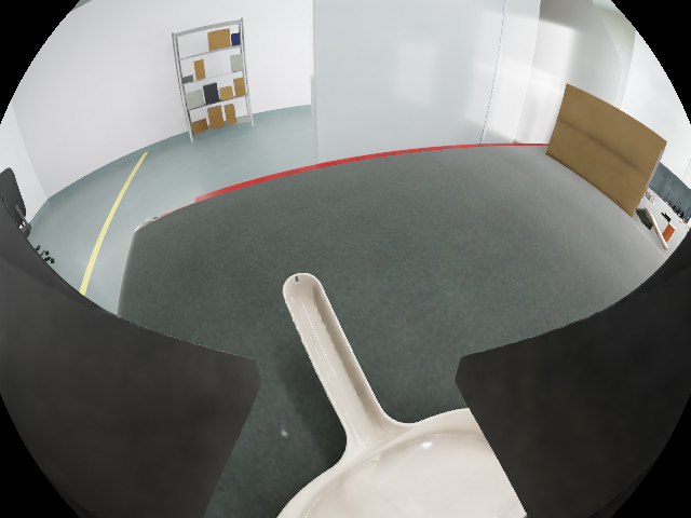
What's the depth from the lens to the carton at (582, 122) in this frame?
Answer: The carton at (582, 122) sits about 22.6 inches away.
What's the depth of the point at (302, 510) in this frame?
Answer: The point at (302, 510) sits about 5.1 inches away.
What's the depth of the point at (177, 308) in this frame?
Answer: The point at (177, 308) sits about 10.6 inches away.
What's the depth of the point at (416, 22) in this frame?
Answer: The point at (416, 22) sits about 16.6 inches away.
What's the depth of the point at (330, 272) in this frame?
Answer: The point at (330, 272) sits about 12.5 inches away.
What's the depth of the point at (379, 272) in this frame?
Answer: The point at (379, 272) sits about 12.5 inches away.
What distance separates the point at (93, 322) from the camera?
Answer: Depth: 0.8 inches.
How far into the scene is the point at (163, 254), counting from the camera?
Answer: I'd say 13.4 inches.
